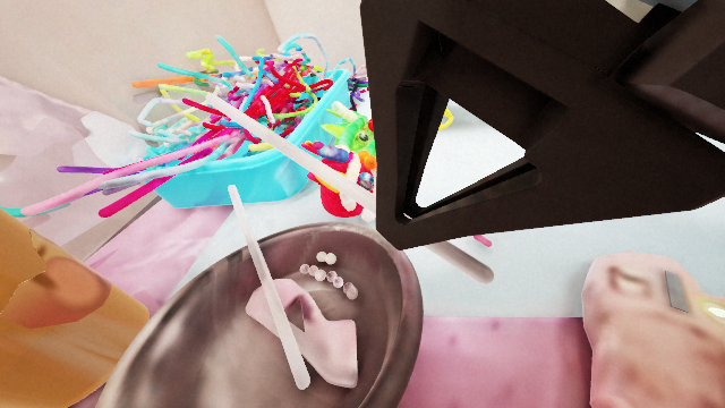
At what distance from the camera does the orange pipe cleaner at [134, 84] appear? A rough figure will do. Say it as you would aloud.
Thirty centimetres
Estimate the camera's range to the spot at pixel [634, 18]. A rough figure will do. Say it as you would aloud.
Fifty-two centimetres
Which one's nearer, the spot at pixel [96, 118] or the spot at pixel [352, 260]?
The spot at pixel [352, 260]
